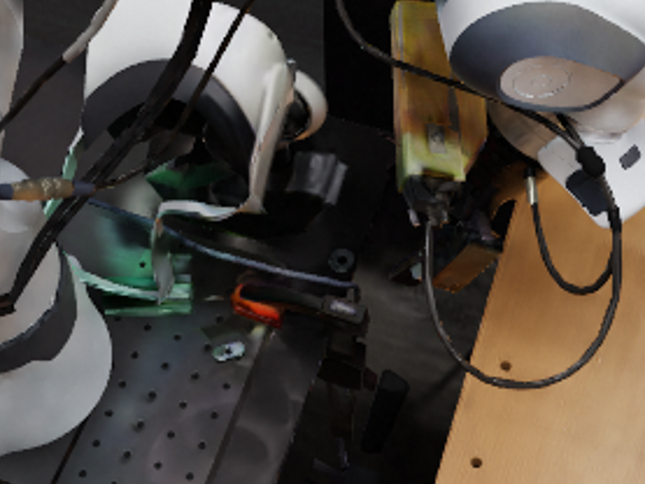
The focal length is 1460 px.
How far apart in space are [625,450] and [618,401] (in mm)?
38

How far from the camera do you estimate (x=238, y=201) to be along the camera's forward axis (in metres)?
1.215

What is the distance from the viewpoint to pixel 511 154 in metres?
0.943

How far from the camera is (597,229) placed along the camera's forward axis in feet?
3.849

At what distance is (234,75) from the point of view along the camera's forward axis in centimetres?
102.2

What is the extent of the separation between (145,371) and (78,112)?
10.49 inches

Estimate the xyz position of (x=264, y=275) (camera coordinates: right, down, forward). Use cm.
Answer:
(-4.6, 2.7, 116.5)

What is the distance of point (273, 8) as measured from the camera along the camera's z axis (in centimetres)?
238.7

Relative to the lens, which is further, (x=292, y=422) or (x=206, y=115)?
(x=292, y=422)

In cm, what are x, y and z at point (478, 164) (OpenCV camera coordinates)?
(10.0, -5.1, 96.1)

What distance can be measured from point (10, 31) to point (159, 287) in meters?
0.328

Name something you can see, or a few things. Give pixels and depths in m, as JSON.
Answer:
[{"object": "white curved shell", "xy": [254, 87], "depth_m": 1.023}]

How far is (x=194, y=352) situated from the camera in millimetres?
1133

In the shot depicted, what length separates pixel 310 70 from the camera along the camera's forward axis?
232.1cm

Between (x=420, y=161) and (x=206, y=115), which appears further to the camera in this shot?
(x=206, y=115)

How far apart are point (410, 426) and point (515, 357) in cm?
91.3

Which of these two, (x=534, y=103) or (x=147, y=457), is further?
(x=147, y=457)

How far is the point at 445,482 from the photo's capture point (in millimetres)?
1072
